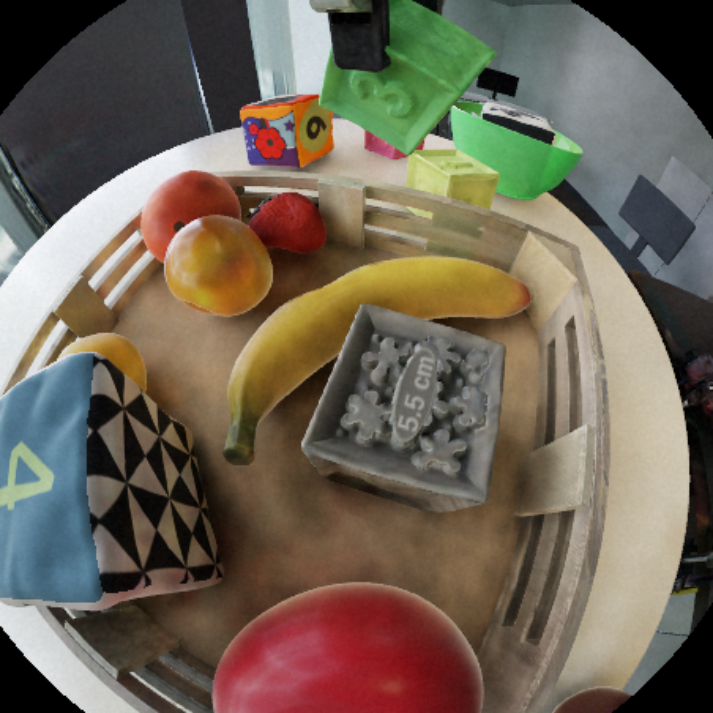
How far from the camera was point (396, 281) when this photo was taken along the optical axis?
0.135 m

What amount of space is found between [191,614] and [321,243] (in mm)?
214

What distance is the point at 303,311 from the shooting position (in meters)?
0.125

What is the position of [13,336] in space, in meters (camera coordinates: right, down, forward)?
(-0.387, -0.030, 0.172)

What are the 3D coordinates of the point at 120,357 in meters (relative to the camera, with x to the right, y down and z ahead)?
(-0.113, -0.001, 0.111)

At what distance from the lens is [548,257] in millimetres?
138

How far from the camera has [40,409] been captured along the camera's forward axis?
0.054 m

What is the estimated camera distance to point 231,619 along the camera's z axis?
0.084 metres

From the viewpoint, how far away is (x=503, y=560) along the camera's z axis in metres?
0.100

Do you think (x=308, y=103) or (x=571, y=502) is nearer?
(x=571, y=502)

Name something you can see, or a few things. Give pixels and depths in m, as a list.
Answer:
- red apple (333,707): 0.027 m
- red strawberry (302,227): 0.164 m
- yellow banana (308,341): 0.123 m
- green block (420,51): 0.068 m
- grey block (393,426): 0.080 m
- blue block (87,440): 0.052 m

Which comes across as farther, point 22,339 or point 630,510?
point 22,339

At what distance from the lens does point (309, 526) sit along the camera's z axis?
4.34 inches

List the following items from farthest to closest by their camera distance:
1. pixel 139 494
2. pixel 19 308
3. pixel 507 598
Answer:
pixel 19 308 > pixel 507 598 > pixel 139 494

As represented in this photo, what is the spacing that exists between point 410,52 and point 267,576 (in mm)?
215

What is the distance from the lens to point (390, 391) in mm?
88

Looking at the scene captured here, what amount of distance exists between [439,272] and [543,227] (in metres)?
0.205

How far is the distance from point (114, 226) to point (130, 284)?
0.603ft
